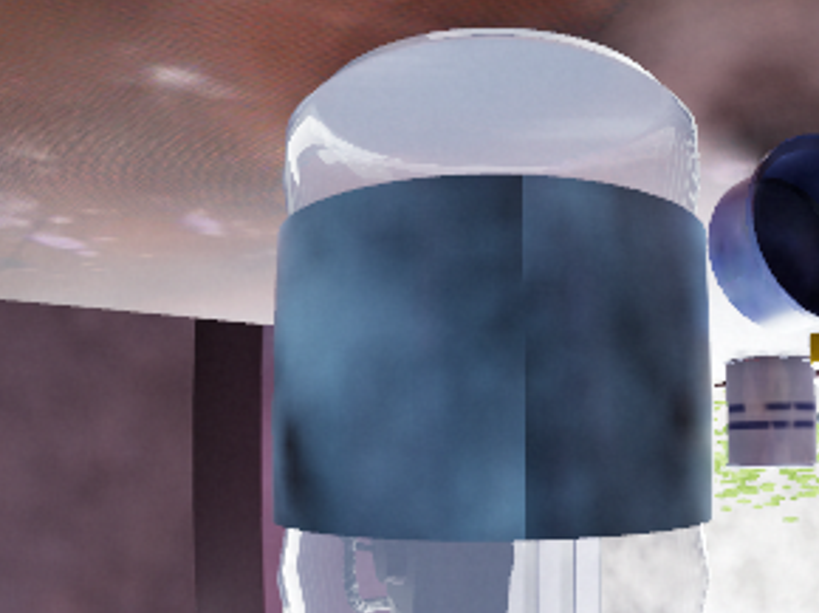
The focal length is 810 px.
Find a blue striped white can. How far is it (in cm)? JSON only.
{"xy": [775, 382], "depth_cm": 43.7}
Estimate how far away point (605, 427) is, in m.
0.088
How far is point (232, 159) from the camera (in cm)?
13.8
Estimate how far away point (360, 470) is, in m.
0.089
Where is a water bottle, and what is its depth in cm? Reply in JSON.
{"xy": [410, 396], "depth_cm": 8.7}
